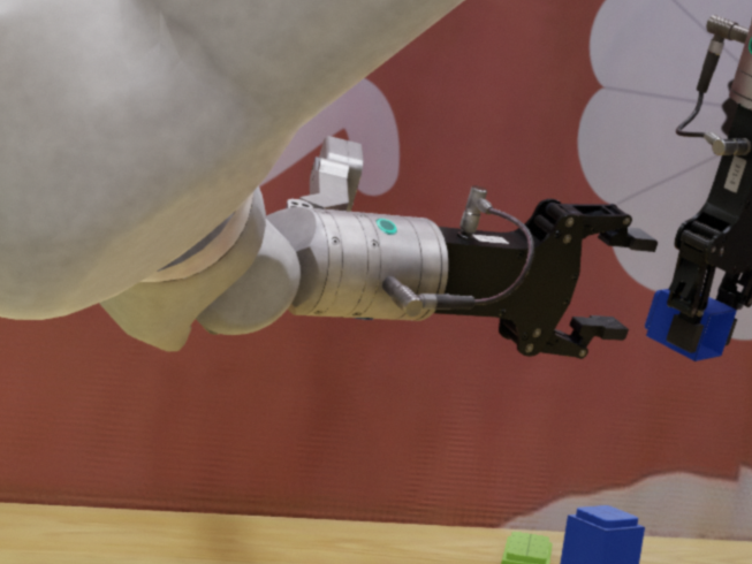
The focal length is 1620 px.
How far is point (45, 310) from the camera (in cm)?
48.8
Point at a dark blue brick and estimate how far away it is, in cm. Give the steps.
Pixel: (608, 563)
Edges: (563, 545), (640, 557)
Size in pixels = √((640 − 563)² + (557 − 545)²) = 78 px
True size ≈ 4.4 cm
Distance = focal length × true size ÷ size in pixels = 1620 × 4.4 ÷ 78 = 91.4 cm
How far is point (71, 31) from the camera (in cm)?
44.1
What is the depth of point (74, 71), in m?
0.439
